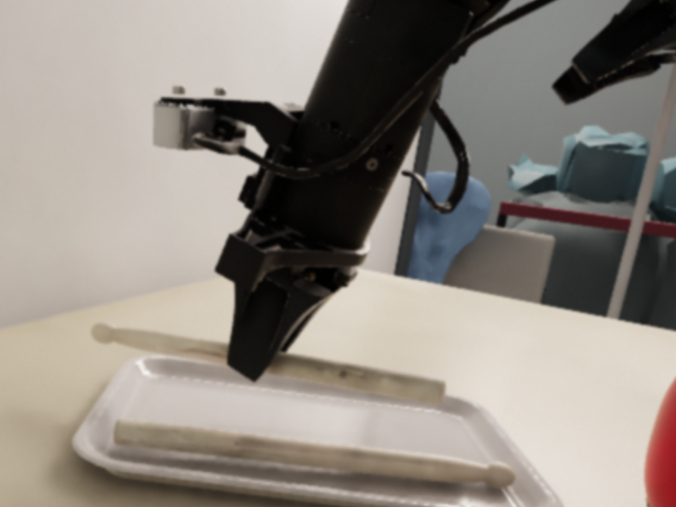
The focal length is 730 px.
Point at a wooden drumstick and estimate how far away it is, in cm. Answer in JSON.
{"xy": [316, 454], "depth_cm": 40.3}
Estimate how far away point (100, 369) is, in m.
0.540
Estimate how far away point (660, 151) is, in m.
1.595
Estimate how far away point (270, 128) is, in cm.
36.6
